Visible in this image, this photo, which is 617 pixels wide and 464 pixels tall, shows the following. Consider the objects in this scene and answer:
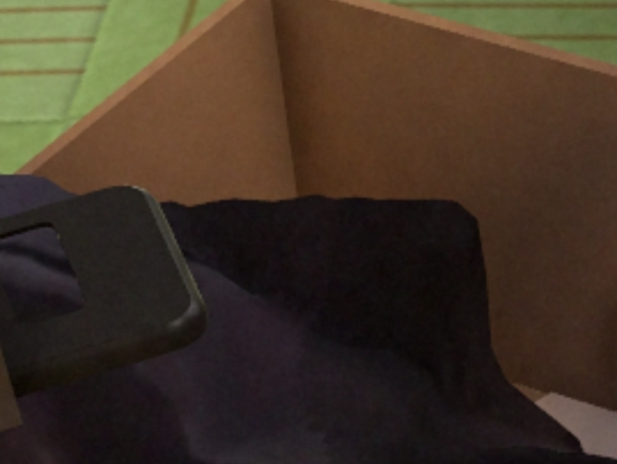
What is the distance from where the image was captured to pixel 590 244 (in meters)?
1.156

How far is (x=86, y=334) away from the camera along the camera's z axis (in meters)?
1.021

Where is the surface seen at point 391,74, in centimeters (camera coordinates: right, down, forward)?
(1.5, -2.9, 117.5)

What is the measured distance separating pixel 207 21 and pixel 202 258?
0.064 m

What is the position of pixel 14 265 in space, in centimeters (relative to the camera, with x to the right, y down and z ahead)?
(-5.1, 0.6, 111.0)

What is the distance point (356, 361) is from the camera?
1.113 metres

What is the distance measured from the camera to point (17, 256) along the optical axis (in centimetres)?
111.2

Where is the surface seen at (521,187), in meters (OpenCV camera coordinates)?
(0.038, -0.008, 1.162)

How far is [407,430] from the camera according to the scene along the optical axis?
43.35 inches

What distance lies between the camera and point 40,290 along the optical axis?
1107mm

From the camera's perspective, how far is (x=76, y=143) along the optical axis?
3.776ft

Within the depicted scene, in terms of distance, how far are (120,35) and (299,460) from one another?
0.226 metres

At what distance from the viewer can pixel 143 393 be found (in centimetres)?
110.0

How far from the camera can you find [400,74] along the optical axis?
117.4 cm
